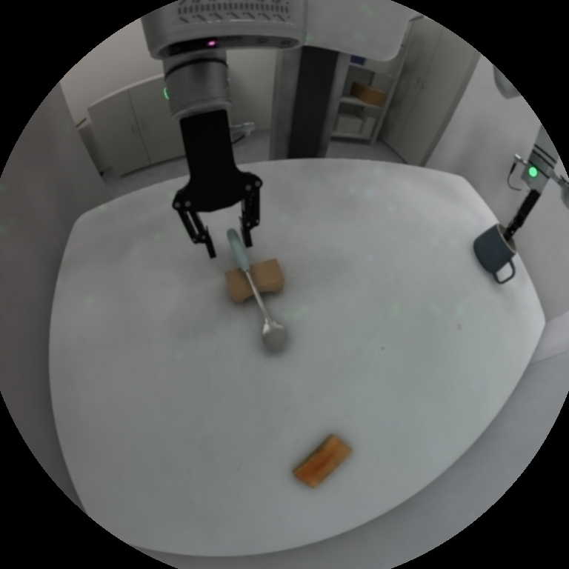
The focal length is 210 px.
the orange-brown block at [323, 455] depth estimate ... 155 mm.
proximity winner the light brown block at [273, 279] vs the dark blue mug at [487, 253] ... The light brown block.
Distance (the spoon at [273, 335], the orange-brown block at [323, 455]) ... 135 mm.
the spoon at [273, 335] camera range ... 196 mm.
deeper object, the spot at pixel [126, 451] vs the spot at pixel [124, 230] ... The spot at pixel [124, 230].
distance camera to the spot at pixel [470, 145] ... 416 mm.
